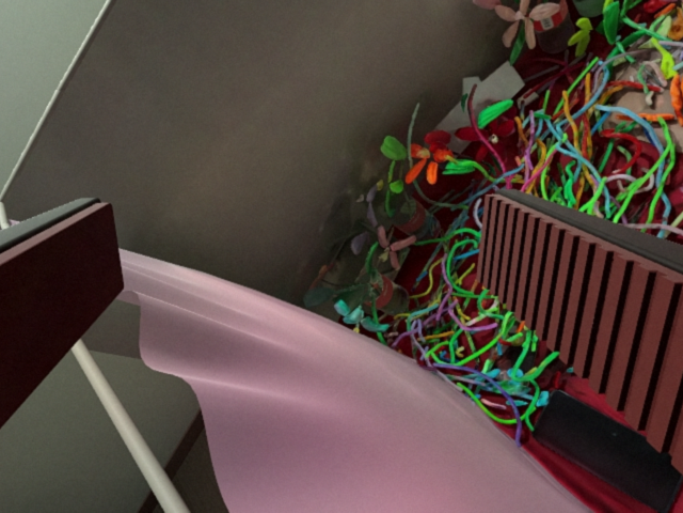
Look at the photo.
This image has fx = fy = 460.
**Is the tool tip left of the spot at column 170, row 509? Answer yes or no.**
no

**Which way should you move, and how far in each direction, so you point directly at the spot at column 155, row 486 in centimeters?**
6.1 centimeters to the left, 12.2 centimeters down

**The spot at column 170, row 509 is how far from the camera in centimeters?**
18.5 centimeters

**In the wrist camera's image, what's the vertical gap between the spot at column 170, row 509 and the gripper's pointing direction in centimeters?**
12.3 centimeters down

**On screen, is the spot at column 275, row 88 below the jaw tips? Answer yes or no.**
no

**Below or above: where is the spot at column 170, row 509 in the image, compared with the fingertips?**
below

